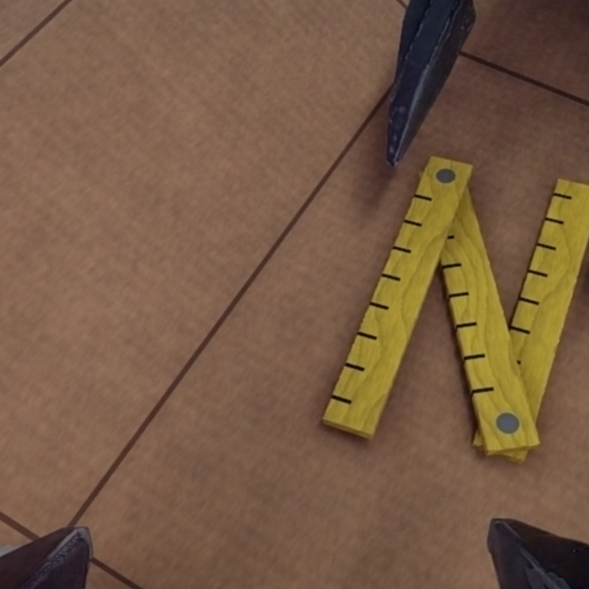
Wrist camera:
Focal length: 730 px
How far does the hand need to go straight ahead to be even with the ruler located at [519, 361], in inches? 4.9 inches or so.
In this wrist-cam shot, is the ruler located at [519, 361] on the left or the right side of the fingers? Right, I think.
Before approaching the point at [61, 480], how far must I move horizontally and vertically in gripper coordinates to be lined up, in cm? In the gripper's own frame, pointing the fingers straight at the point at [61, 480] calls for a shift of 7.1 centimeters to the left and 5.5 centimeters down.
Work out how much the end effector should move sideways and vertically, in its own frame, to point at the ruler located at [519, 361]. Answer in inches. Move 2.8 inches to the right and 1.2 inches down.
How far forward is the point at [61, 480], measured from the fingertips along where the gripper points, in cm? I'd say 9.1 centimeters.
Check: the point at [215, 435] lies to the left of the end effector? yes
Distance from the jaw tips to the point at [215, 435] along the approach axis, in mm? About 108 millimeters.
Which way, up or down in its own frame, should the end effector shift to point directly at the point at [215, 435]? In the gripper frame, pointing straight at the point at [215, 435] requires the gripper to move down.
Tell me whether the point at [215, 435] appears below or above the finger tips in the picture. The point at [215, 435] appears above the finger tips in the picture.
